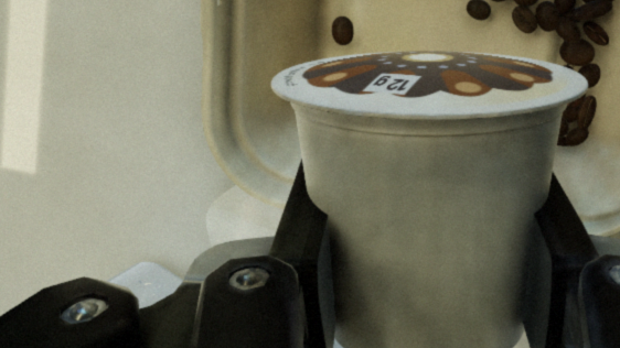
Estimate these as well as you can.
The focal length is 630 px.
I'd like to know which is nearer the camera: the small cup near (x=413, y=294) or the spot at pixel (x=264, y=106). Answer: the small cup near (x=413, y=294)
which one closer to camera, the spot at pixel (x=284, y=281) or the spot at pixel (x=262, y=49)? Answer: the spot at pixel (x=284, y=281)
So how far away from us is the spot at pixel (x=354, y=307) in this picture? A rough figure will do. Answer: about 10 cm
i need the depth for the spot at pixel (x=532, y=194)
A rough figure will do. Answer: about 9 cm
